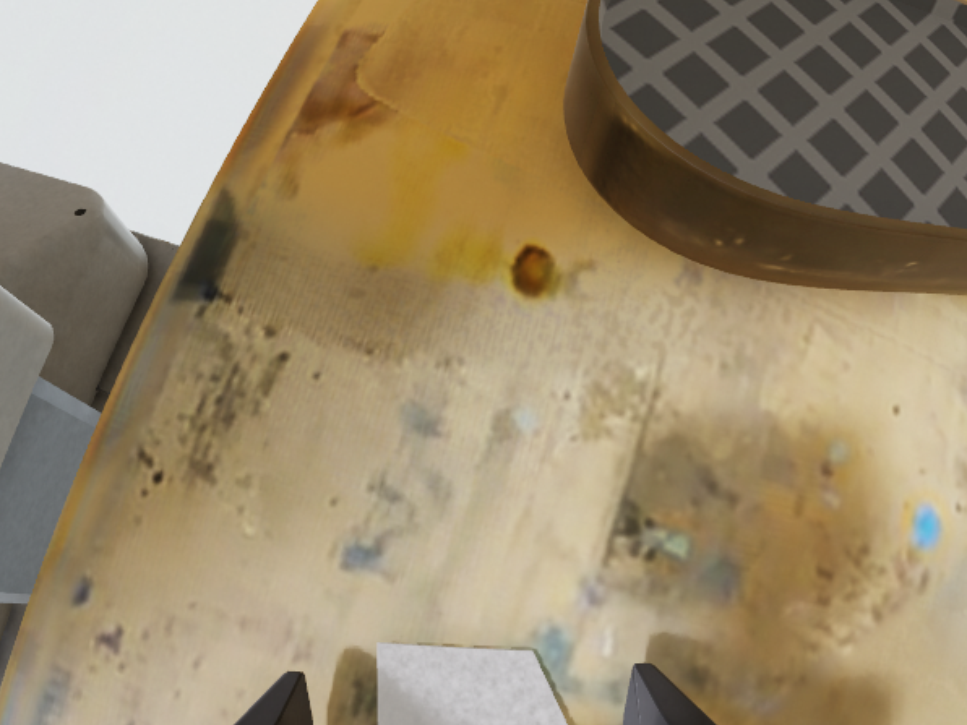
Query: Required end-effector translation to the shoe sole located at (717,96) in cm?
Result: right 4.9, up 8.9, forward 6.2
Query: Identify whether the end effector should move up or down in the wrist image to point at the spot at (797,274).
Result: up
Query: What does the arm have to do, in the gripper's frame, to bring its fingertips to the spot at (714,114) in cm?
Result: right 4.8, up 8.6, forward 5.9
